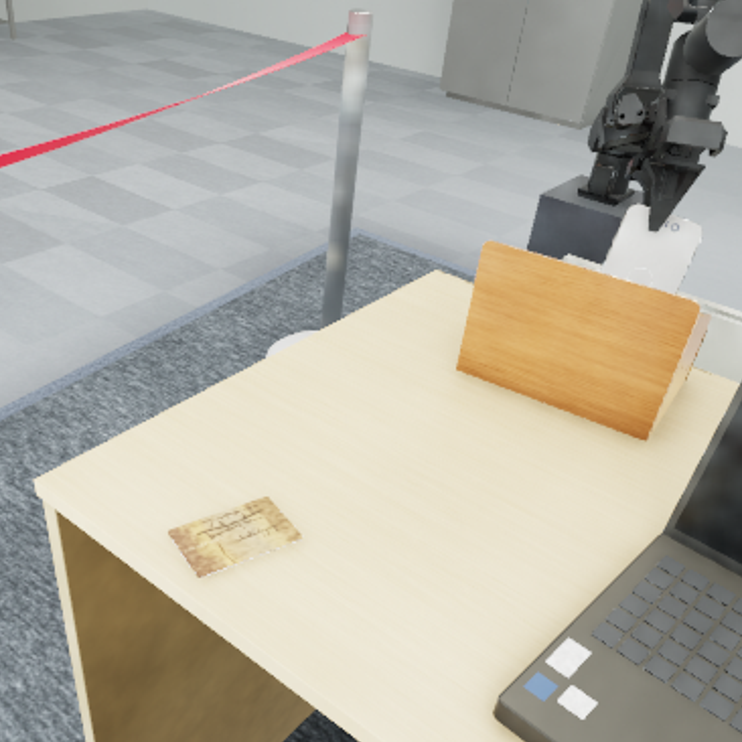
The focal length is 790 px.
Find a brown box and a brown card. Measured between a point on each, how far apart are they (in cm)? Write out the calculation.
Brown box: pixel (613, 345), depth: about 68.1 cm
Brown card: pixel (226, 538), depth: about 57.4 cm
Difference across the image: about 36.0 cm
Depth difference = 68.1 - 57.4 = 10.7 cm
Straight-line distance = sqrt(difference across the image^2 + depth difference^2) = sqrt(36.0^2 + 10.7^2) = 37.6 cm
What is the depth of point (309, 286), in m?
2.556
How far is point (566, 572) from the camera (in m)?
0.570
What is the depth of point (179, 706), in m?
0.932
